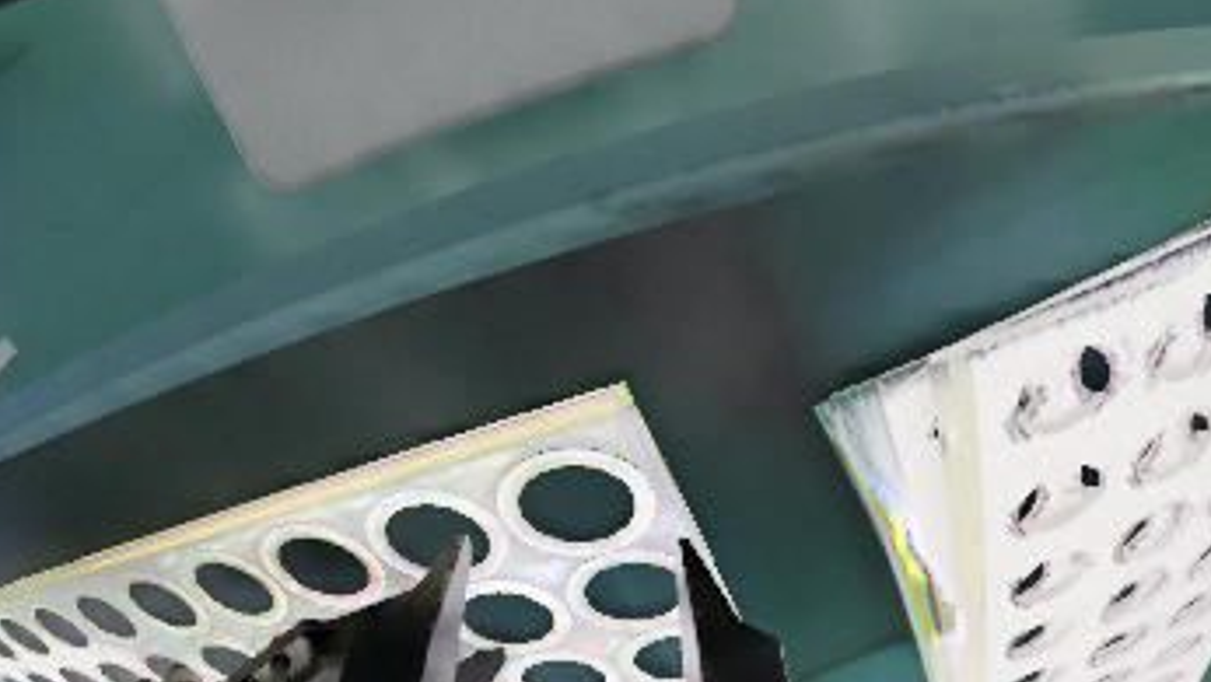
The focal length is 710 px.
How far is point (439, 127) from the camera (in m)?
0.685
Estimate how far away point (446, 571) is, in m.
0.124
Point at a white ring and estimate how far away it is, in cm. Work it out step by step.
Position in the image: (628, 533)
Opposite edges: (497, 503), (653, 503)
Size in pixels = 653 - 497 = 156 px
Real size ≈ 3.3 cm
Depth = focal length × real size / size in pixels = 710 × 3.3 / 156 = 15.0 cm
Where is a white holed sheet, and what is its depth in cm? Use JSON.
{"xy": [218, 536], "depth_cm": 16.1}
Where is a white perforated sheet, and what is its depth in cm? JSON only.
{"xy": [1135, 393], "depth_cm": 12.4}
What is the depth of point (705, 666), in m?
0.101
